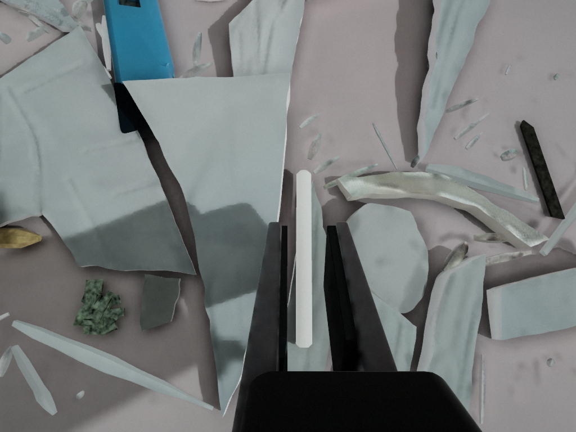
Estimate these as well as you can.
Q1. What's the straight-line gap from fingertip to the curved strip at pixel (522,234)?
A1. Right now, the curved strip at pixel (522,234) is 10.7 cm from the gripper tips.

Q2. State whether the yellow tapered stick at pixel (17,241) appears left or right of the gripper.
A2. With respect to the fingers, the yellow tapered stick at pixel (17,241) is located on the left.

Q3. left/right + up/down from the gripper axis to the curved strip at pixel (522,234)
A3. The in-plane displacement from the gripper axis to the curved strip at pixel (522,234) amounts to 10.1 cm right and 1.3 cm down.

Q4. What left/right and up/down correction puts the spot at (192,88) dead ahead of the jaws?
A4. The in-plane displacement between the gripper axis and the spot at (192,88) amounts to 5.1 cm left and 4.5 cm up.

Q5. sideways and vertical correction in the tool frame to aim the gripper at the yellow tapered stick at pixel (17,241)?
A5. The in-plane displacement from the gripper axis to the yellow tapered stick at pixel (17,241) amounts to 13.1 cm left and 1.5 cm down.

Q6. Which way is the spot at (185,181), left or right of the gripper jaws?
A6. The lateral correction needed for the spot at (185,181) is to the left.

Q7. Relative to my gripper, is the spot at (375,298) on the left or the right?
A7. The spot at (375,298) lies to the gripper's right.

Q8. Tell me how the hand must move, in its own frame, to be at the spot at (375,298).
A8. The fingertips will meet the spot at (375,298) after a gripper-frame move of 3.1 cm right, 3.2 cm down and 1.2 cm forward.

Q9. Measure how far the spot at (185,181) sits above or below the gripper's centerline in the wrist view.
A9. Seen from the wrist camera, the spot at (185,181) sits off the gripper axis vertically, at 0.9 cm up.

